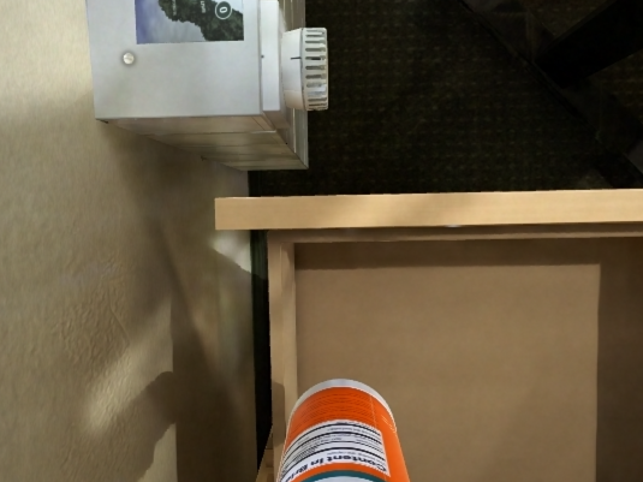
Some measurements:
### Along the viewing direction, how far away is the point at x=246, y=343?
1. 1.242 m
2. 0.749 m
2

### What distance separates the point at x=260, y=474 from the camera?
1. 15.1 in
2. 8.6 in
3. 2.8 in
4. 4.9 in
1

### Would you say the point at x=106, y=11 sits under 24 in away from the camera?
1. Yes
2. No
1

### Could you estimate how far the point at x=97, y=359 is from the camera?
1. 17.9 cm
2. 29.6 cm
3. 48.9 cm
2

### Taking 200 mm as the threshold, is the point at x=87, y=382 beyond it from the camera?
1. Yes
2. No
1

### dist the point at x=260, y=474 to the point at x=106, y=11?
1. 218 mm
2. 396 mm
2

